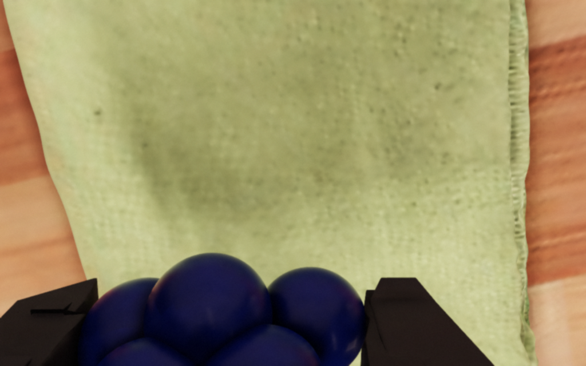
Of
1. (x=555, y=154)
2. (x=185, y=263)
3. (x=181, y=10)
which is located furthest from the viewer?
(x=555, y=154)

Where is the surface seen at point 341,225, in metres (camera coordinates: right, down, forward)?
(0.011, 0.009, 0.126)

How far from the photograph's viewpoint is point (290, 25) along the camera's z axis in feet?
0.368

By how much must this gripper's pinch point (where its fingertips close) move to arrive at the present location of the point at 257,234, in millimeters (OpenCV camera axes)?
(3, -16, 31)

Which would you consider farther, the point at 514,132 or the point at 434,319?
the point at 514,132

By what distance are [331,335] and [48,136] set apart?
3.06 inches

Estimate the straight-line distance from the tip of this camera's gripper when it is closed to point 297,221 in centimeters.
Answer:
3.7

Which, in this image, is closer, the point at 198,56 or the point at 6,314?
the point at 6,314

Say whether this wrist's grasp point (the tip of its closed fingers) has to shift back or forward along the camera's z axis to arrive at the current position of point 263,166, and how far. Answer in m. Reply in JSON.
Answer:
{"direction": "forward", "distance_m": 0.026}

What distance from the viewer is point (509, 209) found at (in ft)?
0.402

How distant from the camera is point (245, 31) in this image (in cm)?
11.3

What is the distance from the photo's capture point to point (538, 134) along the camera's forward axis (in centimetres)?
13.2

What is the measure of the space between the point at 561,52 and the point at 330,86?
5.3 centimetres

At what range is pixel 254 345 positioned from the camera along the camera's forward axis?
7.1 cm

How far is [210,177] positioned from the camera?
4.83 inches

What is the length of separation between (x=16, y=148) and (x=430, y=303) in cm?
10.1

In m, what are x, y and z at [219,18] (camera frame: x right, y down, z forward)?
(-0.015, -0.033, 0.113)

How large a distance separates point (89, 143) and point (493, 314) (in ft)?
0.322

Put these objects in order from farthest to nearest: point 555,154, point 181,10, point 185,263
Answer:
point 555,154 > point 181,10 > point 185,263

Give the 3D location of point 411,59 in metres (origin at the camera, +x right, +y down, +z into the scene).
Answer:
(0.023, -0.025, 0.113)

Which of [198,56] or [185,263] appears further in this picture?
[198,56]

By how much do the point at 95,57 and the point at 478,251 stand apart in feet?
0.300

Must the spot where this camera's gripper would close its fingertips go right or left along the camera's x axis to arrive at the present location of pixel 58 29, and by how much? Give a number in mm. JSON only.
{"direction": "left", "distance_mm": 37}

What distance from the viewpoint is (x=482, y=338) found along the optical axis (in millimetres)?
133

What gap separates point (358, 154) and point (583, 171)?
0.057 meters

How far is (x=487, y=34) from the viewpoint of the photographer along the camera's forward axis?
4.36 inches

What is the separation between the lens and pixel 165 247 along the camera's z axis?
129mm
